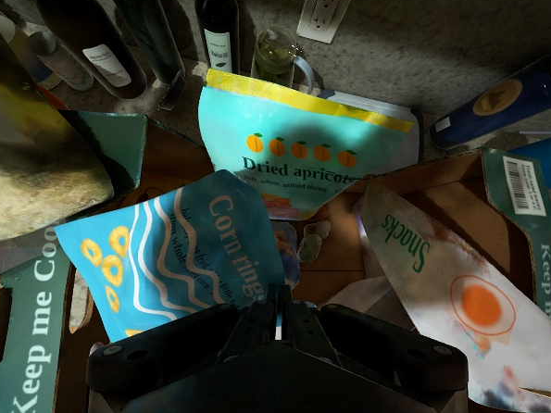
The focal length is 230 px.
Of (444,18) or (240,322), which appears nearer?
(240,322)

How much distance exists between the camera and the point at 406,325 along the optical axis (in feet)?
0.799

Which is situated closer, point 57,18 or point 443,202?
point 57,18

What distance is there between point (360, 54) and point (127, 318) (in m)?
0.567

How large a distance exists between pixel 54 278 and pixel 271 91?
26.6 cm

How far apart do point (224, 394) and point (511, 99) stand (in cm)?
64.4

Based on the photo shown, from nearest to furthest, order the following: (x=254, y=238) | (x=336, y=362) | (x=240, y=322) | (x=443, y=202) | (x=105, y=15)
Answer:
(x=336, y=362) → (x=240, y=322) → (x=254, y=238) → (x=105, y=15) → (x=443, y=202)

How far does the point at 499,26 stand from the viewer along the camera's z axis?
0.361 m

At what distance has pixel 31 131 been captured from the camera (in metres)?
0.191

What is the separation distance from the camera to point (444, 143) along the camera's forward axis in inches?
23.08

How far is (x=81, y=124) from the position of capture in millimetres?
222

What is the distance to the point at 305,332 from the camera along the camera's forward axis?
8.3cm

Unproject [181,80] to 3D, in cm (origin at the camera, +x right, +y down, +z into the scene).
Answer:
(-19.2, -26.0, 46.2)

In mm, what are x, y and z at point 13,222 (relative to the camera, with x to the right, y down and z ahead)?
(-177, 11, 159)

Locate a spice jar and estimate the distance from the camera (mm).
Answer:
(35, 41), 399 mm

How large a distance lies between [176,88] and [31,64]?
0.262 m

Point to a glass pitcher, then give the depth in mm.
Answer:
(274, 64), 399 mm

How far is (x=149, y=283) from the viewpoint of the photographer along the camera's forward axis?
14.4 cm

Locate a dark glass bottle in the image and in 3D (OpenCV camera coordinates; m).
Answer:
(99, 38), at (-0.280, -0.269, 0.361)

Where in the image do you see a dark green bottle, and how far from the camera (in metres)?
(157,49), 0.422 metres

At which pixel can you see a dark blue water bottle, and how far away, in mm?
(523, 99), 401 mm

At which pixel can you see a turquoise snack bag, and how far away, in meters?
(291, 139), 0.274 meters

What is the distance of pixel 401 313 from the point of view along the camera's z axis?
26.5 cm
